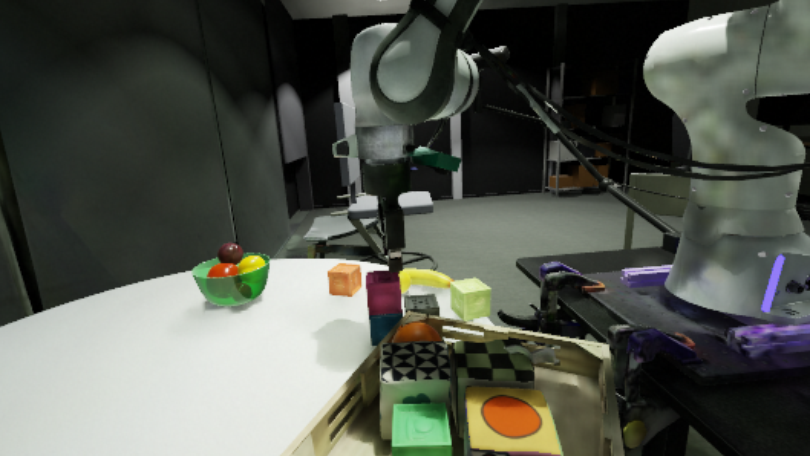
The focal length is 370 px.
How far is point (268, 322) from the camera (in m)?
0.703
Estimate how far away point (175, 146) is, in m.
1.804
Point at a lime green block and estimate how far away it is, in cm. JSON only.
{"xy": [464, 294], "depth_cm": 65.0}
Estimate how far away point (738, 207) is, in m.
0.485
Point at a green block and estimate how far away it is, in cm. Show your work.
Position in the image: (424, 453)
Opposite edges: (392, 449), (451, 447)
Apparent span = sqrt((451 - 392)^2 + (449 - 447)^2) = 59 px
True span: about 5.3 cm
Depth = focal length * true span / apparent span = 370 * 5.3 / 59 = 33.2 cm
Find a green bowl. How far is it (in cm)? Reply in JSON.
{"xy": [239, 286], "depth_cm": 72.9}
